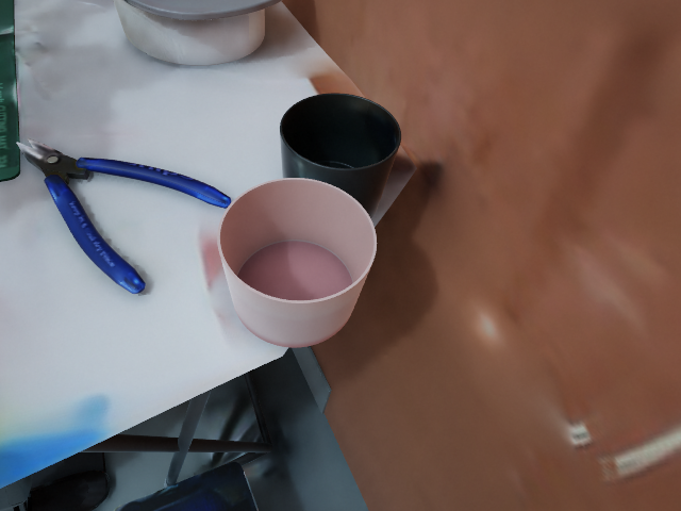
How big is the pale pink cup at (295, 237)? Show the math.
Real span ≈ 8.3 cm
Opposite edges: (279, 178), (324, 340)
Span in the image = √((324 − 279)² + (340 − 178)²) = 168 px
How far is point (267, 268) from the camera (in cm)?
22.4
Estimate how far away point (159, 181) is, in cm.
24.7
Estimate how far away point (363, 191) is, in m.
0.221
